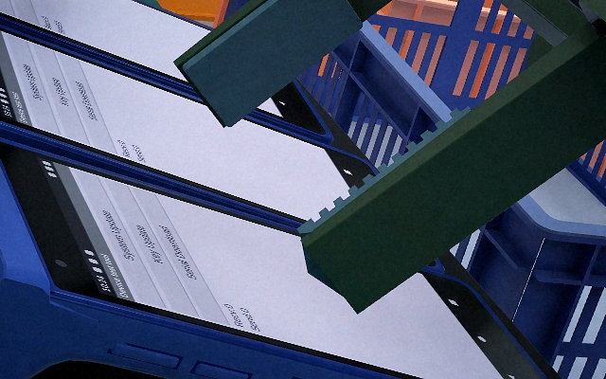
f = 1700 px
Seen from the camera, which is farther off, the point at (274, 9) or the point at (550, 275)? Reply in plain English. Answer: When the point at (274, 9) and the point at (550, 275) are compared by camera distance, the farther is the point at (550, 275).
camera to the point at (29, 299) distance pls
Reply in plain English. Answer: The distance between the lens and the point at (29, 299) is 375 mm.
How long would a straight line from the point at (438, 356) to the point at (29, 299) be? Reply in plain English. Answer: The direct distance between the point at (438, 356) and the point at (29, 299) works out to 126 mm.
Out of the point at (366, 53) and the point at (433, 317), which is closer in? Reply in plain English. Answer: Comparing the point at (366, 53) and the point at (433, 317), the smaller distance from the camera belongs to the point at (433, 317).
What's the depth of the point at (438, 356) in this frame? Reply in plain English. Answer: The z-distance from the camera to the point at (438, 356) is 454 mm.
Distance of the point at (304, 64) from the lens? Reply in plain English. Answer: The point at (304, 64) sits 455 mm from the camera.
